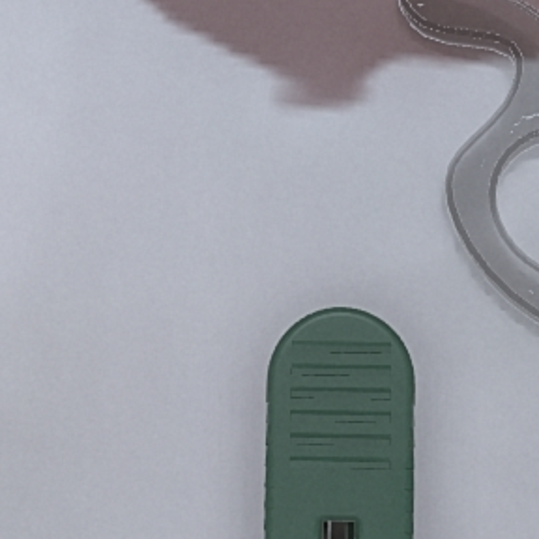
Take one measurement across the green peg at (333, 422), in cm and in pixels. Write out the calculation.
Real span ~ 1.1 cm
Opposite edges: (265, 422), (415, 422)
Span in the image = 415 - 265 = 150 px
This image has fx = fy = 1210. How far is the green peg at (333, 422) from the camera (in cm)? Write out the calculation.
Distance = focal length * real span / span in the image = 1210 * 1.1 / 150 = 8.9 cm
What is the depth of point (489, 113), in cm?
12.2
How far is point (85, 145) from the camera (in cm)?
12.1
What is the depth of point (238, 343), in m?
0.113
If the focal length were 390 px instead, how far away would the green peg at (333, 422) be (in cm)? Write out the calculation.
Distance = focal length * real span / span in the image = 390 * 1.1 / 150 = 2.9 cm
